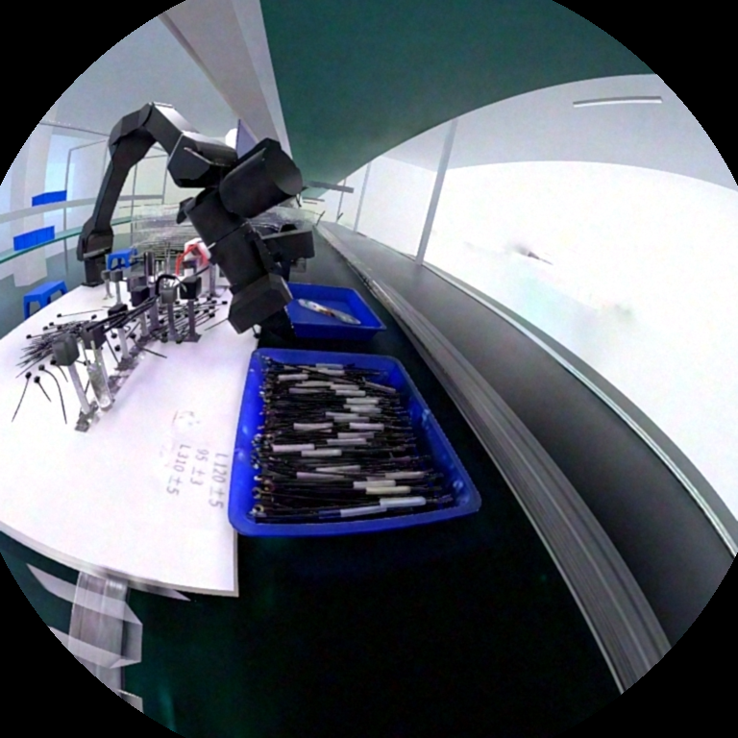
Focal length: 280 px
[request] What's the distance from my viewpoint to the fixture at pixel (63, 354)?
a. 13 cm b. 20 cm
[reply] a
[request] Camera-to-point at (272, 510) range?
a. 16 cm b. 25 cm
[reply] a
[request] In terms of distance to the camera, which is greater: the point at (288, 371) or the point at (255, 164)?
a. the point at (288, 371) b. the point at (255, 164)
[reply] a
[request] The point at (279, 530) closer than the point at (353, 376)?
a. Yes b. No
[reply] a
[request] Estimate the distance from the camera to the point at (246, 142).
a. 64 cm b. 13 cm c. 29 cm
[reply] c
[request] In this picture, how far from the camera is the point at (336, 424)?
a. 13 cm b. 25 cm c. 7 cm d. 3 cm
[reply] b
